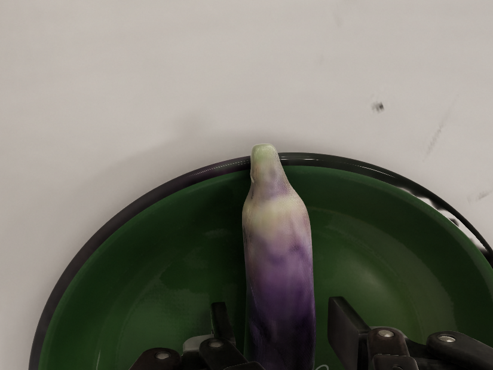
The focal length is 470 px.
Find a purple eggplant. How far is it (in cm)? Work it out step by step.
Pixel: (279, 257)
Edges: (245, 269), (313, 268)
Size in pixels = √((313 - 245)² + (269 - 268)²) = 68 px
True size ≈ 2.7 cm
Depth = focal length × true size / size in pixels = 470 × 2.7 / 68 = 18.7 cm
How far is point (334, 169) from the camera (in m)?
0.18
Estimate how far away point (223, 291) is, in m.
0.22
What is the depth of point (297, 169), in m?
0.18
